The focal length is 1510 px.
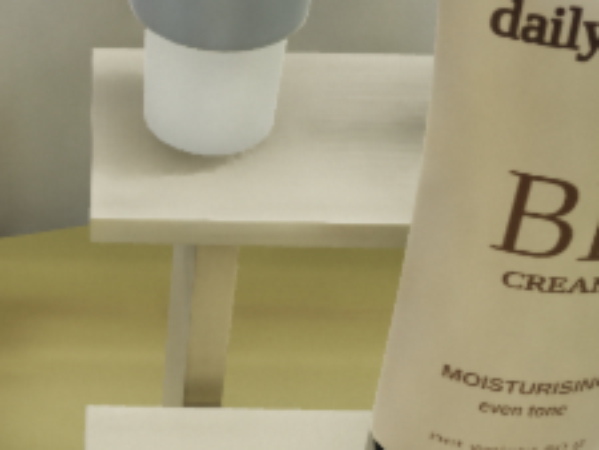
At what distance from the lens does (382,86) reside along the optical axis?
0.28 m

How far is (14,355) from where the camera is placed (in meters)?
0.38

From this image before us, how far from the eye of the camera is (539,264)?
0.652 feet

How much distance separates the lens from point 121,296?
0.40 metres

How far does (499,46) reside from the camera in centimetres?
18.2

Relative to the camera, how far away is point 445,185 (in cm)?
19.7

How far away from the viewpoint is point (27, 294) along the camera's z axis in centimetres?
39.8
